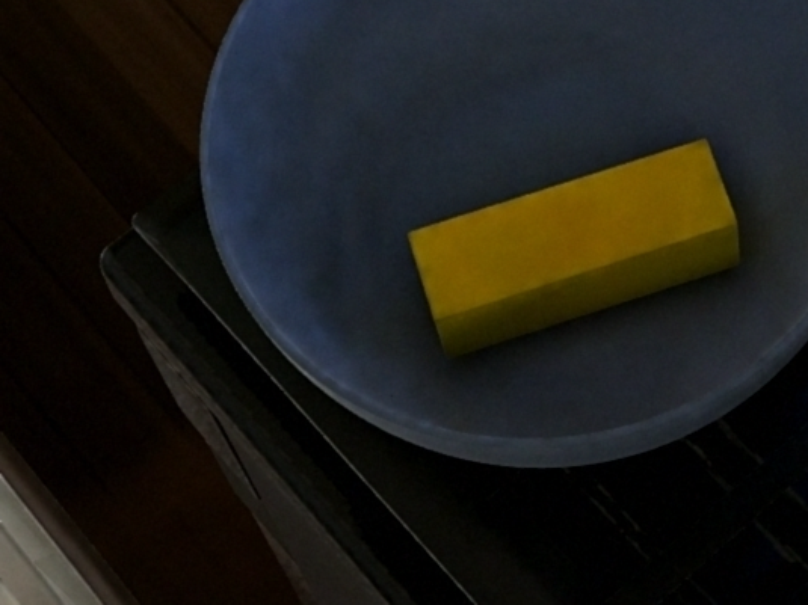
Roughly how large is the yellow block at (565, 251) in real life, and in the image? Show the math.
Real size ≈ 8.1 cm
Opposite edges: (427, 295), (729, 200)
Size in the image = √((729 - 427)² + (295 - 200)²) = 317 px
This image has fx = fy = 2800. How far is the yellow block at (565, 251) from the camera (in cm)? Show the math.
Distance from the camera = focal length · real size / size in the image = 2800 · 8.1 / 317 = 71.5 cm
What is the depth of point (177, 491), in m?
1.701
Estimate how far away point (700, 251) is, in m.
0.726
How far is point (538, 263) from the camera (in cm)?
71.4
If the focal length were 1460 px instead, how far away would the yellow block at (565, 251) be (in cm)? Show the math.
Distance from the camera = focal length · real size / size in the image = 1460 · 8.1 / 317 = 37.3 cm
